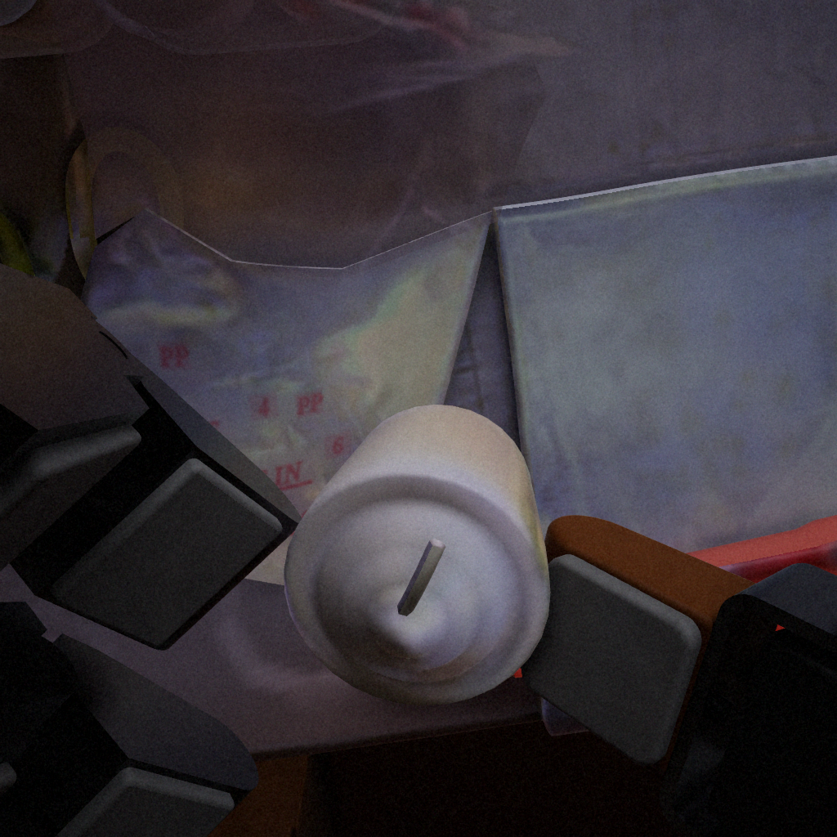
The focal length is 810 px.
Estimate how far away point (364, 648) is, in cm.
11.3
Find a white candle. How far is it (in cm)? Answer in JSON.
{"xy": [449, 622], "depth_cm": 10.9}
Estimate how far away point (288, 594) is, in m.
0.12
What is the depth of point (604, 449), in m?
0.26
